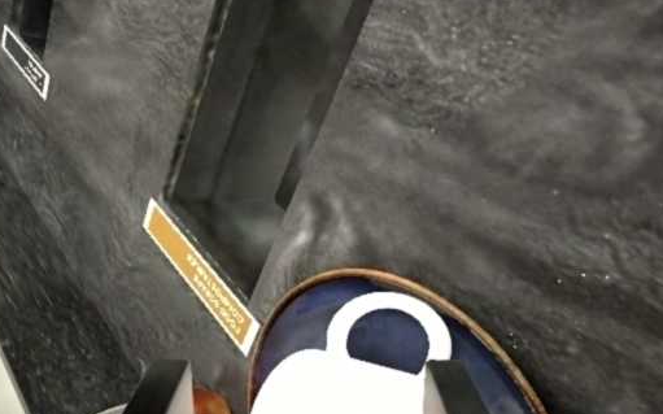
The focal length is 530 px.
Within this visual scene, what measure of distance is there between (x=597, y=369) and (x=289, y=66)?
366 mm

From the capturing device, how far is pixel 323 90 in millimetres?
696

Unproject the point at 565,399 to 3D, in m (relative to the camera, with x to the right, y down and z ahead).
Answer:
(0.109, 0.090, 0.254)

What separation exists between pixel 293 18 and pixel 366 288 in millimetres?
275

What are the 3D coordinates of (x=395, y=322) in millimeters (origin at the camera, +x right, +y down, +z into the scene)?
(36, 66, 308)

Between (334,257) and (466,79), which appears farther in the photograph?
(334,257)

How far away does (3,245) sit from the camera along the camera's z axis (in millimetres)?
613

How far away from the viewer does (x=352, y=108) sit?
1.076 ft

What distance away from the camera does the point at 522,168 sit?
10.26 inches

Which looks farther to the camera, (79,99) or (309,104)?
(79,99)

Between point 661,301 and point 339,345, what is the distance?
156mm

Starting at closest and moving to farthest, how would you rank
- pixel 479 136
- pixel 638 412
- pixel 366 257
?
1. pixel 638 412
2. pixel 479 136
3. pixel 366 257

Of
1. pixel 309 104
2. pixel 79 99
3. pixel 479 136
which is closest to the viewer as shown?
pixel 479 136

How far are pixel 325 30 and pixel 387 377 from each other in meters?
0.351

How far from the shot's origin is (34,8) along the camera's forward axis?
72.8 cm

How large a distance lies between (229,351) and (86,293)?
261 mm

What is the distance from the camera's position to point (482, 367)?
271 mm

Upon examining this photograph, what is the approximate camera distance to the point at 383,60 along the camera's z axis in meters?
0.311

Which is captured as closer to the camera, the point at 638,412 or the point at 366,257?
the point at 638,412

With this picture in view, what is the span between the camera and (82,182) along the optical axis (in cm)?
59.2

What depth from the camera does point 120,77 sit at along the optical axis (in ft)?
1.708

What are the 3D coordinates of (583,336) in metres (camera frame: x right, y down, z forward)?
(0.114, 0.059, 0.247)

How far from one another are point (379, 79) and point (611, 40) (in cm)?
12.3
